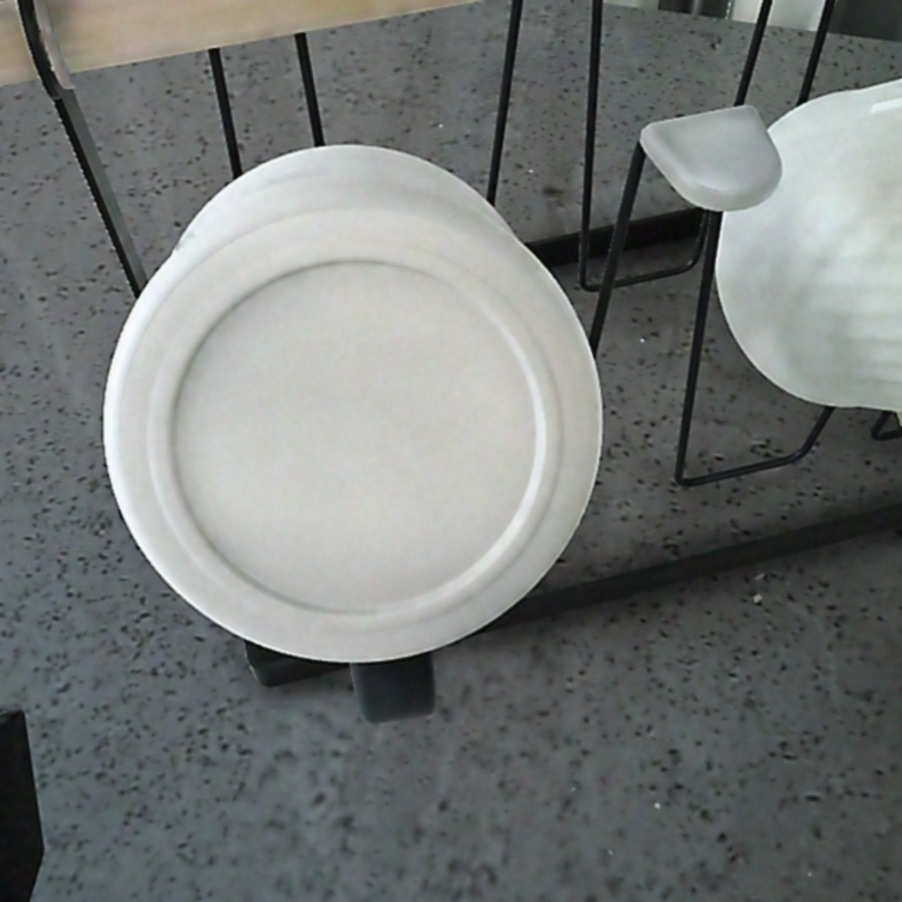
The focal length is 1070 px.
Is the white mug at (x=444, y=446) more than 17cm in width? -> no
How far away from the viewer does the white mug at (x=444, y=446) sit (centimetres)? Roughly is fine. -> 19cm
